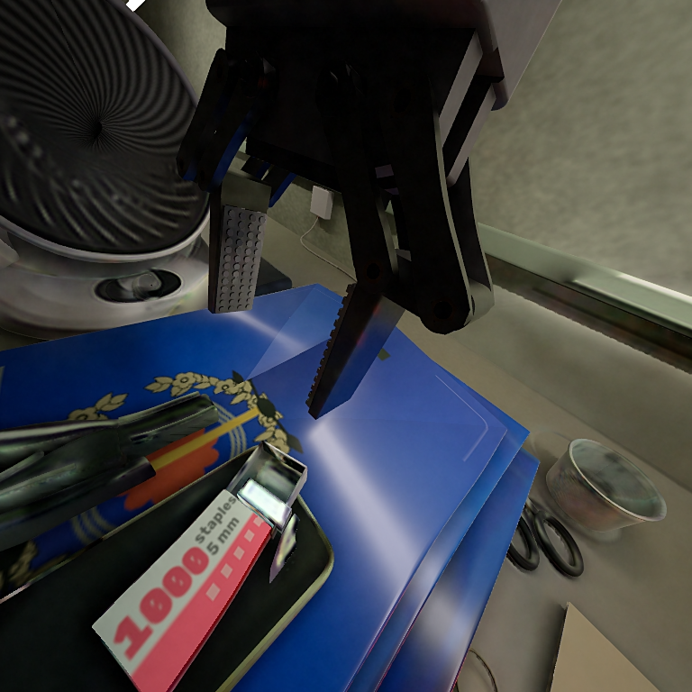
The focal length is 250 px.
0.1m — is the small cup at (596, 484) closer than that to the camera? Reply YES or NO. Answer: NO
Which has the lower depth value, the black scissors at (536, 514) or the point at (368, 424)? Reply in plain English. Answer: Measured from the camera, the closer of the black scissors at (536, 514) and the point at (368, 424) is the point at (368, 424).
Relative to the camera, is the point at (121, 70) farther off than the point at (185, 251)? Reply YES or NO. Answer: NO
